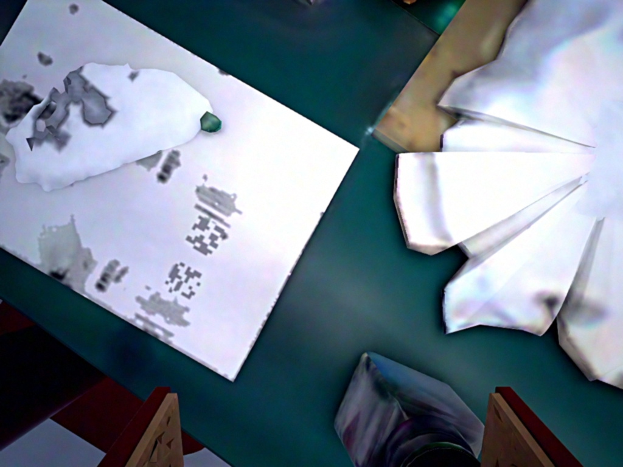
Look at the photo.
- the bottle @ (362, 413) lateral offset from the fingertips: 2.6 centimeters to the right
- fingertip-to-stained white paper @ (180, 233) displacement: 10.1 centimeters to the left; 0.6 centimeters up; 18.6 centimeters forward
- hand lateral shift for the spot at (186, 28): 9.9 centimeters to the left
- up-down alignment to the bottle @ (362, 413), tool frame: 9.0 centimeters down
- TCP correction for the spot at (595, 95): 17.8 centimeters to the right; 10.1 centimeters up
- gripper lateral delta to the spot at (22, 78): 21.9 centimeters to the left
